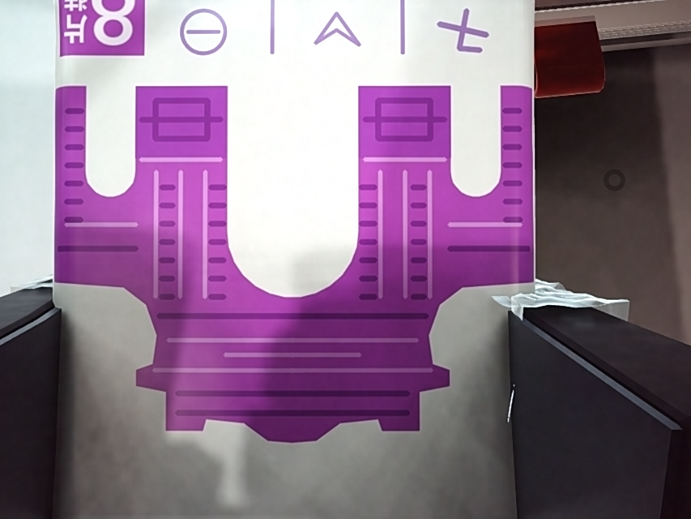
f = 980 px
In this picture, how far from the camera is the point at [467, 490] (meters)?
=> 0.102 m.
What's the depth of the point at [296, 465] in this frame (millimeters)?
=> 102 mm.
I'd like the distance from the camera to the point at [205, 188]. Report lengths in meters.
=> 0.102 m.
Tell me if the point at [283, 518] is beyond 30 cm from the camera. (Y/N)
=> N.
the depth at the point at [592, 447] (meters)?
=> 0.081 m.
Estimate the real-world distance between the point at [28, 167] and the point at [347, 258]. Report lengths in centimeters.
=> 17.2 cm.
